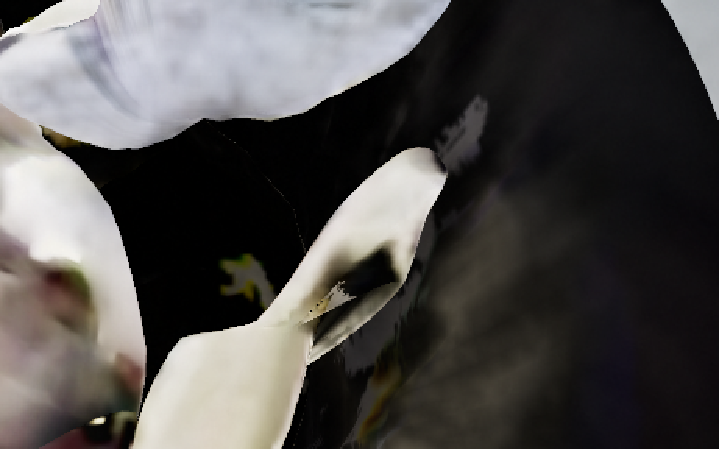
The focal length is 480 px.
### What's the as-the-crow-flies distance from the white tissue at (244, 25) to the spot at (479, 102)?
51 mm.

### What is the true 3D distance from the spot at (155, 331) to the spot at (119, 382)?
43 mm.

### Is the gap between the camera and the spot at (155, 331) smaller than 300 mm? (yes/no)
Yes.

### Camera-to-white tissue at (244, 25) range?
92 mm.

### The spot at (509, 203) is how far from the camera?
88 mm.

